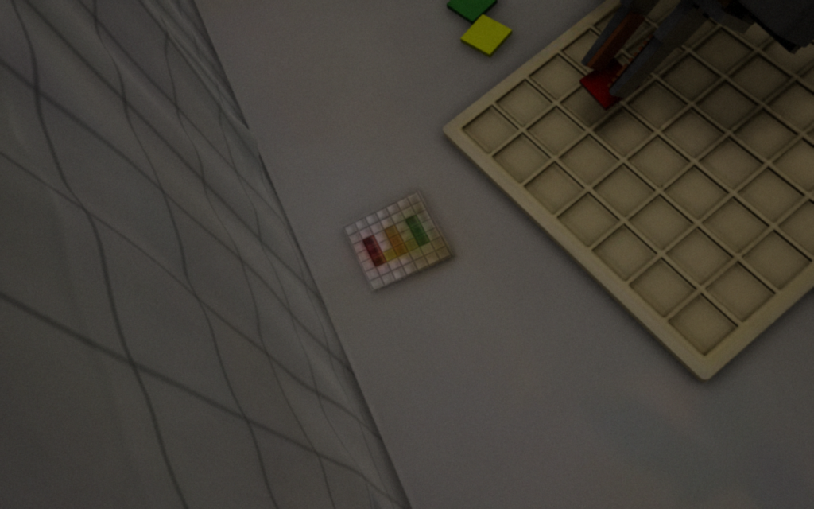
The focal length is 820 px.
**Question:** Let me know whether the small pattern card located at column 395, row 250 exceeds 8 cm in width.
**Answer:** no

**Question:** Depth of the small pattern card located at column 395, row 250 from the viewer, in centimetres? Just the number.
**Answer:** 49.3

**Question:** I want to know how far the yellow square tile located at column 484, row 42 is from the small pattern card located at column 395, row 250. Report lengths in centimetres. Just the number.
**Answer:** 15.9

